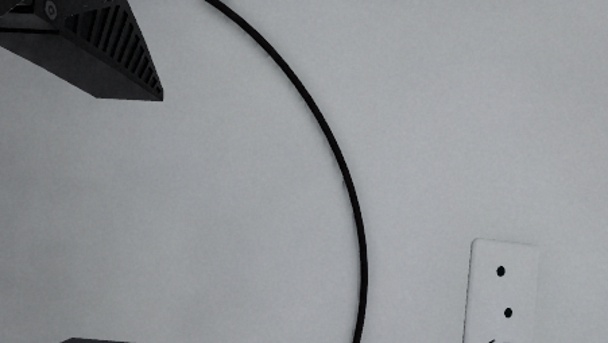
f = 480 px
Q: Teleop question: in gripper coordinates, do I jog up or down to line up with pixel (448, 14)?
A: up
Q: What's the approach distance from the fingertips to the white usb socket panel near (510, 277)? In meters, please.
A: 0.187 meters
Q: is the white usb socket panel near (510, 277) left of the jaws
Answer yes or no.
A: no
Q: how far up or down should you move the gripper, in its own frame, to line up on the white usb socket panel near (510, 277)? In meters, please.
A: 0.042 meters down
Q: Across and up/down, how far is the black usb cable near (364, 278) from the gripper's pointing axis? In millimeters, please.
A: 98 millimeters to the right; 38 millimeters down
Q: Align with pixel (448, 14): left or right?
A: right
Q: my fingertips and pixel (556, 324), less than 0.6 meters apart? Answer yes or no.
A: yes
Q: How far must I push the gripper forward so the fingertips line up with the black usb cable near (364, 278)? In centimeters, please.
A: 13.6 centimeters
